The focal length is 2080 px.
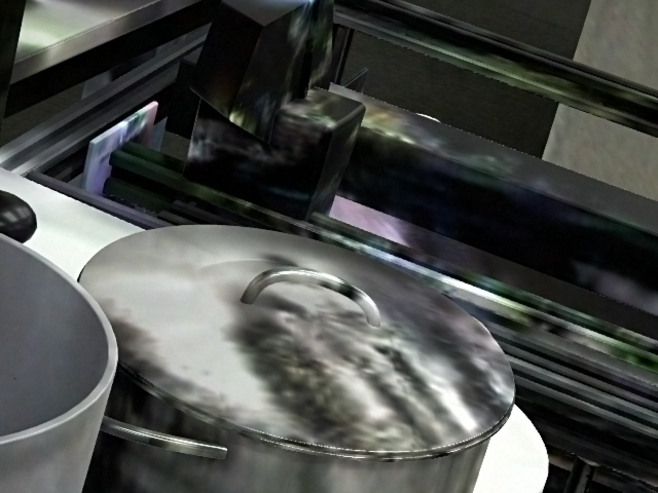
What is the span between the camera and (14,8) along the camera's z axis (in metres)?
0.637

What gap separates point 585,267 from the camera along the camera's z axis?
3.010 ft

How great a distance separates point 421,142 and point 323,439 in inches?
17.35

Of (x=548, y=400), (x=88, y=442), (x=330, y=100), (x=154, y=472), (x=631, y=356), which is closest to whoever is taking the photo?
(x=88, y=442)

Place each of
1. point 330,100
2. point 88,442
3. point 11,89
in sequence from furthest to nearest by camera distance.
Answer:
point 11,89 > point 330,100 > point 88,442

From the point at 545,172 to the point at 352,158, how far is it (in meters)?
0.087

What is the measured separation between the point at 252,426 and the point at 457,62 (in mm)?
682

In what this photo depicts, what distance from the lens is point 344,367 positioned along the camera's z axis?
1.744 ft

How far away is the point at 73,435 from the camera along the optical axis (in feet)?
1.403

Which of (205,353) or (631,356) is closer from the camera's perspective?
(205,353)

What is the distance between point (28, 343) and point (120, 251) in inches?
3.16

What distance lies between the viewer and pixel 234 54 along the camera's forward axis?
2.740ft

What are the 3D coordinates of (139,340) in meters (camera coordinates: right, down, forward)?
(-0.048, 0.024, 0.523)

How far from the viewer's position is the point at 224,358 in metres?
0.522

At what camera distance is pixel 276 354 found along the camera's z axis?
1.733 ft

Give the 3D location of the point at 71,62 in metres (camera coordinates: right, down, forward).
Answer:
(-0.130, -0.093, 1.055)

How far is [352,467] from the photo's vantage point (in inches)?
20.01

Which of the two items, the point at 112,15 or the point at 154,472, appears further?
the point at 112,15

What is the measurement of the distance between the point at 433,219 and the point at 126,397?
1.415 ft

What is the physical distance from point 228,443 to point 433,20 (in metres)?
0.684

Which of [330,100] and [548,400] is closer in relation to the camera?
[548,400]

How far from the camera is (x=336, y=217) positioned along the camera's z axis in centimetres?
102.8

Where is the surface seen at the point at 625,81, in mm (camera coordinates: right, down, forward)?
(163, -91, 1147)
